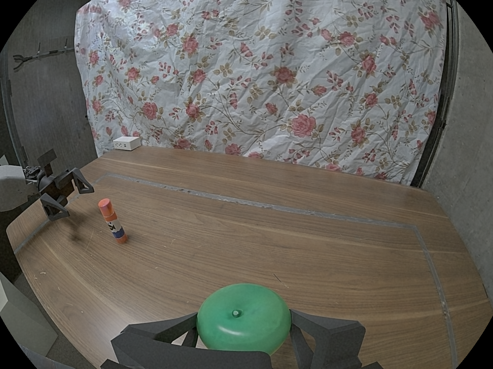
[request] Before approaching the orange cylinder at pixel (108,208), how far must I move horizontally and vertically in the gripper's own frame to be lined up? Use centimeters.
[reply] 25.8 centimeters to the left, 8.1 centimeters up.
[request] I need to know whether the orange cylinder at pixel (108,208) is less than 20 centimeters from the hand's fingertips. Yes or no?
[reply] No.
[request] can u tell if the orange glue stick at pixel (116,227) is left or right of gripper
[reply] Left.
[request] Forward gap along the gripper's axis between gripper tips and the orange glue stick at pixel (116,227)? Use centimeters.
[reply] Approximately 18.9 centimeters.
